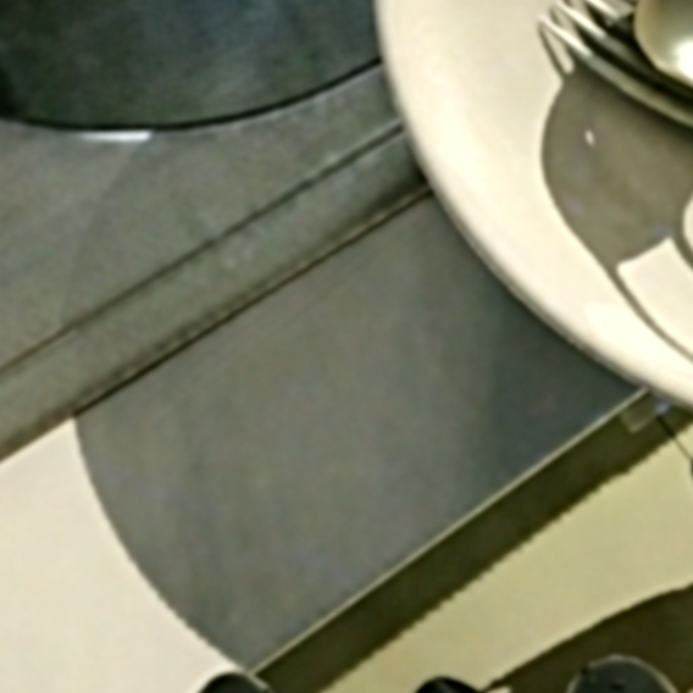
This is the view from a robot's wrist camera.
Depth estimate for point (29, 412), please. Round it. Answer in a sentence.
It's 22 cm away.
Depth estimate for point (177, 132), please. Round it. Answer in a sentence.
It's 24 cm away.
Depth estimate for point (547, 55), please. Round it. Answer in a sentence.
It's 22 cm away.
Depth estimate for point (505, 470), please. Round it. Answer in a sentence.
It's 22 cm away.
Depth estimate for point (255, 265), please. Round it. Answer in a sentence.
It's 23 cm away.
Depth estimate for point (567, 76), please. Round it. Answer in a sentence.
It's 22 cm away.
